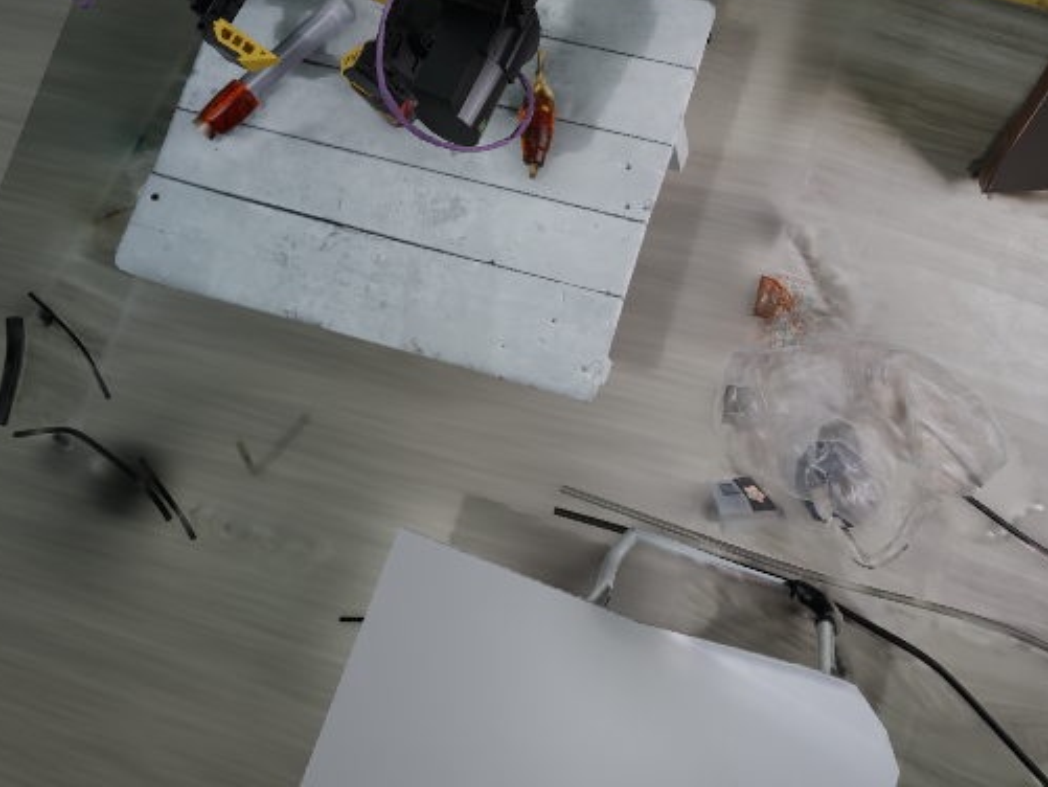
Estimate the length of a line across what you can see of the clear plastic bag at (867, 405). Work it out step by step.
Physical size ≈ 24.7 cm
Edges: (790, 495), (915, 350)
Size in pixels = √((915 − 790)² + (495 − 350)²) = 191 px
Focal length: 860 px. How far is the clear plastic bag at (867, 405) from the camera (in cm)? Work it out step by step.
Distance = focal length × physical size / size in pixels = 860 × 24.7 / 191 = 111.2 cm
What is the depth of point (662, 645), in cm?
93.5
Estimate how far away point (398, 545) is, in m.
0.999
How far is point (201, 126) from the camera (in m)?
1.013
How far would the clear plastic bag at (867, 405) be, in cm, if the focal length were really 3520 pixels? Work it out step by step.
Distance = focal length × physical size / size in pixels = 3520 × 24.7 / 191 = 455.2 cm
